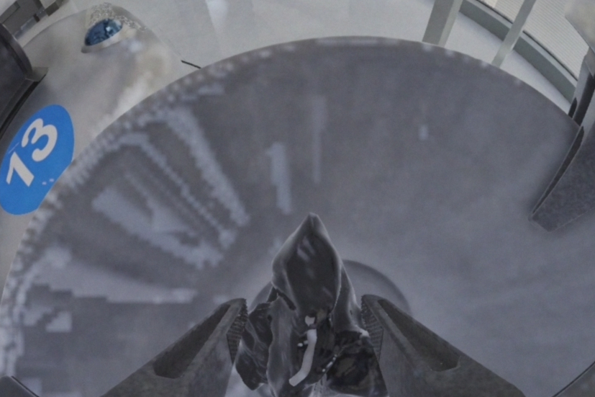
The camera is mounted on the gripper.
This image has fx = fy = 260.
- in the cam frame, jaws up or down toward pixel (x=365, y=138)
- Up.
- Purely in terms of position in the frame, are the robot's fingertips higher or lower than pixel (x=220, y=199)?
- Lower.
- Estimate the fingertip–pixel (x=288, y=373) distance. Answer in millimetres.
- 43 millimeters.
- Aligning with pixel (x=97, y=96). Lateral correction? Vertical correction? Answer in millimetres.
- 162 millimeters to the left; 112 millimeters up.
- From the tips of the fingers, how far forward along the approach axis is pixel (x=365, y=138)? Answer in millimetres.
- 10 millimeters.
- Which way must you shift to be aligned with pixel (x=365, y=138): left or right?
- Right.
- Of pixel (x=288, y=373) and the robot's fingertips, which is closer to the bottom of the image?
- Pixel (x=288, y=373).
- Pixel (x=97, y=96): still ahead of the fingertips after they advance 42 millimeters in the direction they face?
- Yes.
